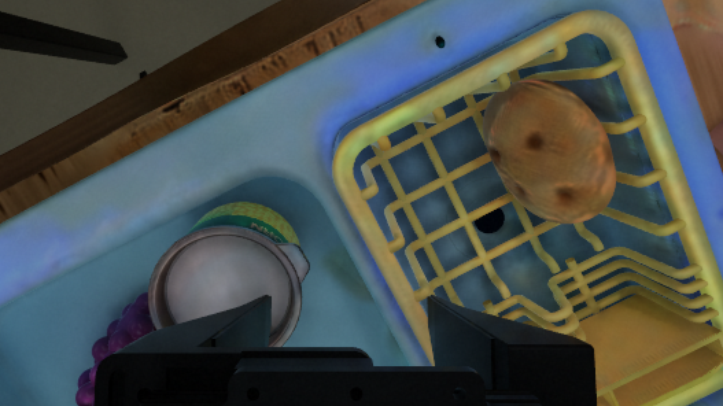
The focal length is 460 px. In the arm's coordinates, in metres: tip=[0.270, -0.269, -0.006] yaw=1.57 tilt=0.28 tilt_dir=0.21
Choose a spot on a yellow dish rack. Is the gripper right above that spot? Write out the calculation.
Yellow dish rack: at (631, 354)
Where the gripper would land: (339, 251)
Gap right in the picture: about 0.132 m
Gap up in the picture: about -0.034 m
Picture right, in the arm's axes = (cos(yaw), sin(yaw)) = (cos(1.57), sin(1.57)) = (0.001, 1.000)
Picture up, in the arm's axes = (-sin(yaw), cos(yaw)) = (-1.000, 0.001)
Move = gap right * picture right + gap up * picture up = 0.132 * (0.001, 1.000) + (-0.034) * (-1.000, 0.001) = (0.034, 0.132) m
Target = tip + move = (0.270, -0.269) + (0.034, 0.132) = (0.304, -0.137) m
Length of the move = sqrt(0.034^2 + 0.132^2) = 0.136 m
Lined up (within 0.02 m)? 0.136 >= 0.02, so no
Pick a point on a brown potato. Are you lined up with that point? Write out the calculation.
Brown potato: at (531, 159)
Where the gripper would land: (339, 251)
Gap right in the picture: about 0.081 m
Gap up in the picture: about 0.057 m
Picture right, in the arm's axes = (cos(yaw), sin(yaw)) = (cos(1.57), sin(1.57)) = (0.001, 1.000)
Picture up, in the arm's axes = (-sin(yaw), cos(yaw)) = (-1.000, 0.001)
Move = gap right * picture right + gap up * picture up = 0.081 * (0.001, 1.000) + 0.057 * (-1.000, 0.001) = (-0.057, 0.081) m
Target = tip + move = (0.270, -0.269) + (-0.057, 0.081) = (0.213, -0.188) m
Length of the move = sqrt((-0.057)^2 + 0.081^2) = 0.099 m
Lined up (within 0.02 m)? 0.099 >= 0.02, so no
